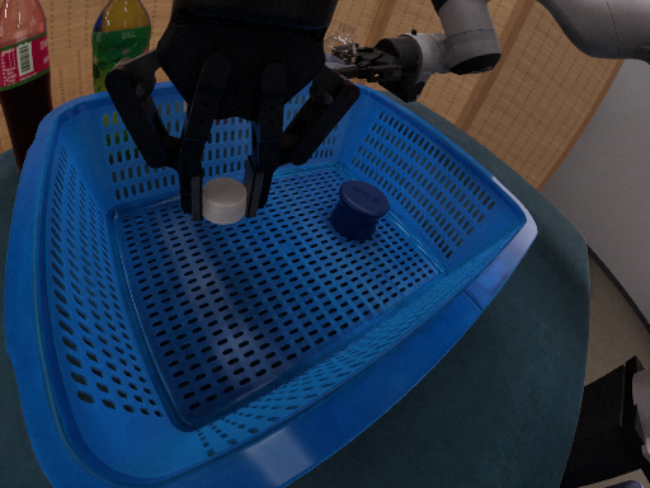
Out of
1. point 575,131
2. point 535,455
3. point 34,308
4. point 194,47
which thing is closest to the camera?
point 34,308

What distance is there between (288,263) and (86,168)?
187 millimetres

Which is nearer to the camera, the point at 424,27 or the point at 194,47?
the point at 194,47

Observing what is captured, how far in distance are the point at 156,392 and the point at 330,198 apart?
9.61 inches

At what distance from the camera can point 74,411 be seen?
5.4 cm

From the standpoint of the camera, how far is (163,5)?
0.585m

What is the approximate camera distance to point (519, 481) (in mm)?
148

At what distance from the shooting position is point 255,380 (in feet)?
0.546

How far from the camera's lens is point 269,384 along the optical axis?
0.167 metres

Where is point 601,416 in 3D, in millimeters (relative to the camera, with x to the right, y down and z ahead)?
(432, 269, 249)

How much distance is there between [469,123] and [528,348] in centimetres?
107.3

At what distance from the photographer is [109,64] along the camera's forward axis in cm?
18.7

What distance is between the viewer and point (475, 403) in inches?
7.70

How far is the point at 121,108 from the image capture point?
102 mm

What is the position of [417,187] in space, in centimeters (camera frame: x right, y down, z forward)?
(9.8, -6.0, 29.5)

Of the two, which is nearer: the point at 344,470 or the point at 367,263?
the point at 344,470

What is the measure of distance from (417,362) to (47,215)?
0.556ft

